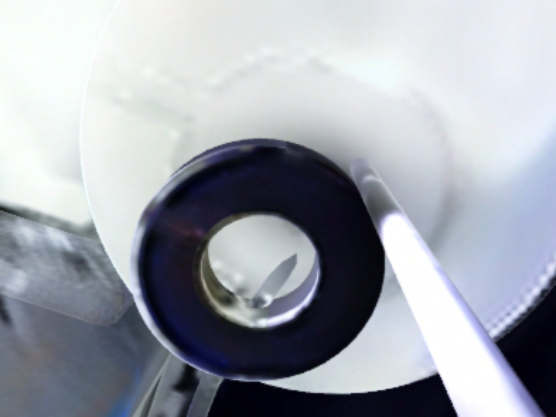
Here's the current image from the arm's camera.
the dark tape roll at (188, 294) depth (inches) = 6.4
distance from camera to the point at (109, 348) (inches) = 9.0
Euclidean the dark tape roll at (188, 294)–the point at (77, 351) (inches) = 3.5
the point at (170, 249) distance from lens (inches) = 6.3
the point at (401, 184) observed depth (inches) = 6.7
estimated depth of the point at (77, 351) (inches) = 8.7
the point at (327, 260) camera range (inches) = 6.3
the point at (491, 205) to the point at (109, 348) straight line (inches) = 7.1
